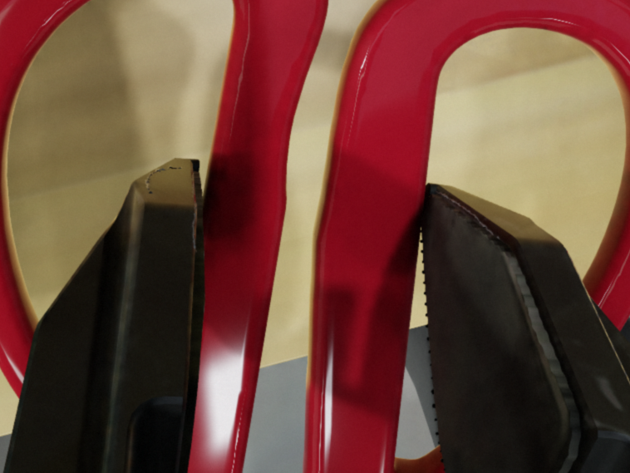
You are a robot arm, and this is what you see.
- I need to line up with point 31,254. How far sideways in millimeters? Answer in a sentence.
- The off-center distance of point 31,254 from the gripper centerline is 57 mm left.
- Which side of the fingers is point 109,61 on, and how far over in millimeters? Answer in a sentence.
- Relative to the jaws, the side-to-side position of point 109,61 is 38 mm left.
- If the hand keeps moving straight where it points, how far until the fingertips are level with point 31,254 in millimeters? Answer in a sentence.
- Counting only the direction the gripper points, point 31,254 is ahead of the jaw tips by 67 mm.
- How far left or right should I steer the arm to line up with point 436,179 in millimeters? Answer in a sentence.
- The lateral offset of point 436,179 from the gripper fingertips is 37 mm right.
